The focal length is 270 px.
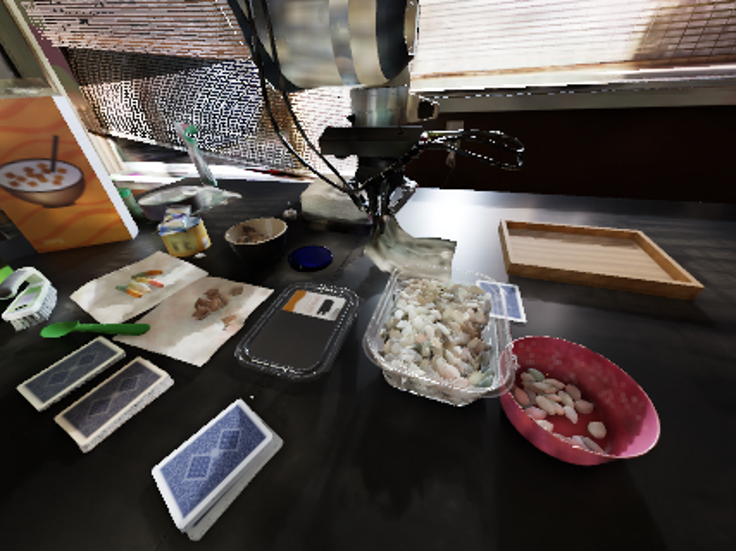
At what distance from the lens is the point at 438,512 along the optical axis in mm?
217

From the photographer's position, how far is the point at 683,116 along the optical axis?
1.041 m

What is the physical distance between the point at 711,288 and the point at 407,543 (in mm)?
590

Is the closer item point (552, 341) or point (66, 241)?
point (552, 341)

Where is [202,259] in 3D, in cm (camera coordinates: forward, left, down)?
(54.2, 34.8, -3.5)

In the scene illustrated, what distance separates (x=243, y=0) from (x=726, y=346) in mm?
657

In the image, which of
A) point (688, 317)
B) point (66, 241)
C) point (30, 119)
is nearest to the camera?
point (688, 317)

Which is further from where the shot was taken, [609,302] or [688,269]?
[688,269]

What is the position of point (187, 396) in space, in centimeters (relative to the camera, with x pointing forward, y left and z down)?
(29.5, 20.7, 13.8)

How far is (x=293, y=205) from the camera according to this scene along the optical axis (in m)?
0.785

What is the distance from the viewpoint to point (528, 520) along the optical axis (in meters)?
0.214

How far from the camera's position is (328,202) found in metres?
0.607

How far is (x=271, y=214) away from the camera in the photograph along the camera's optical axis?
734 mm

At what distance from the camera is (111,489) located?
224 millimetres

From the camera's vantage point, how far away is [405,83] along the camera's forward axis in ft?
1.169

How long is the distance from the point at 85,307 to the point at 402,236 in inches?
22.55

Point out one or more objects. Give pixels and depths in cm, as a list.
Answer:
- orange box (2, 130): 45.6 cm
- clear container (505, 338): 28.2 cm
- paper towel (100, 307): 41.4 cm
- pink bowl (633, 426): 24.9 cm
- clear lid (286, 328): 37.7 cm

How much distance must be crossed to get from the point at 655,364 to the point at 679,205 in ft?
2.165
